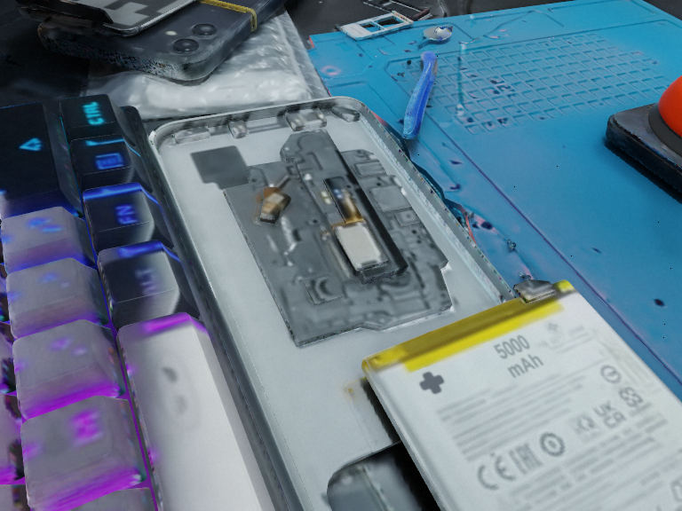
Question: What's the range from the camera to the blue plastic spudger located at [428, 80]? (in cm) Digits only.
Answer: 23.8

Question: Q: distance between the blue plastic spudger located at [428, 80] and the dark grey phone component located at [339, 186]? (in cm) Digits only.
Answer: 9.0

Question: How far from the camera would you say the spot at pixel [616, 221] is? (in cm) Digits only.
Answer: 19.4

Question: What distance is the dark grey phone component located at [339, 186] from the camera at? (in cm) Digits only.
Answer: 17.6

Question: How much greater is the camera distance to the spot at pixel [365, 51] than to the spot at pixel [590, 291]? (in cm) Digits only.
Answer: 10.3

